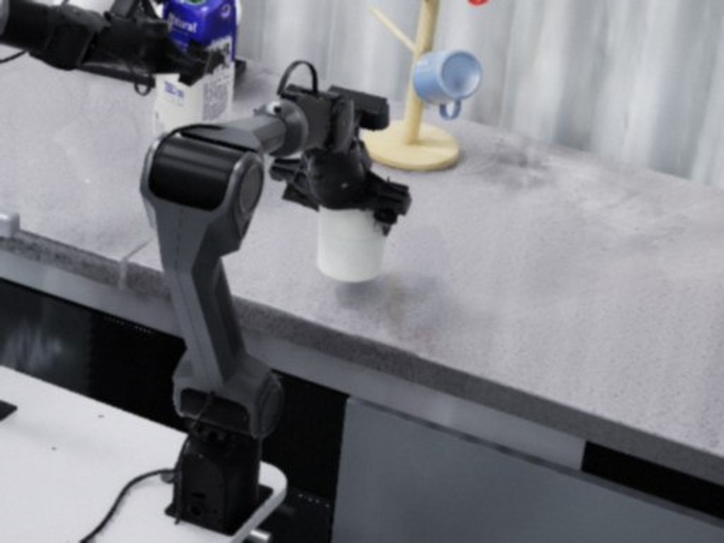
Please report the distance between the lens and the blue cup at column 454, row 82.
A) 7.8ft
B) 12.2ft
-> A)
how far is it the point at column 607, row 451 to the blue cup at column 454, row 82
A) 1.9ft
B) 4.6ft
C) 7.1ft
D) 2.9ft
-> A)
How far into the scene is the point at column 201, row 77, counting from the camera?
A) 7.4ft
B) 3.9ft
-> A)
